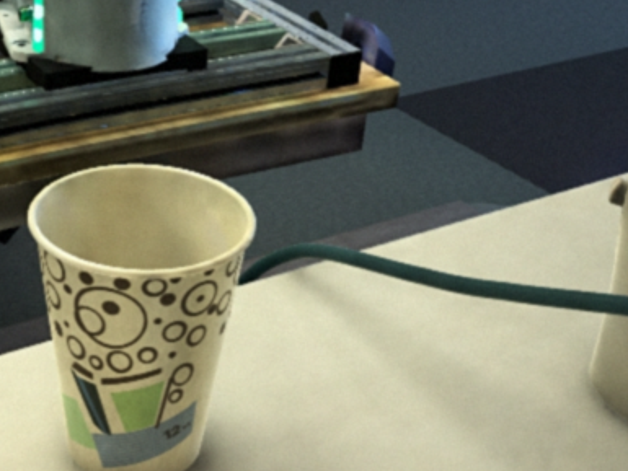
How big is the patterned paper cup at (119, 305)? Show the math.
Actual size ≈ 13.1 cm
Edges: (79, 464), (156, 164)
Size in the image = √((156 − 79)² + (464 − 164)²) = 310 px
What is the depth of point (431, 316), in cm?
60.4
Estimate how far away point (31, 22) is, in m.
1.107
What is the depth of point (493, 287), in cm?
50.7
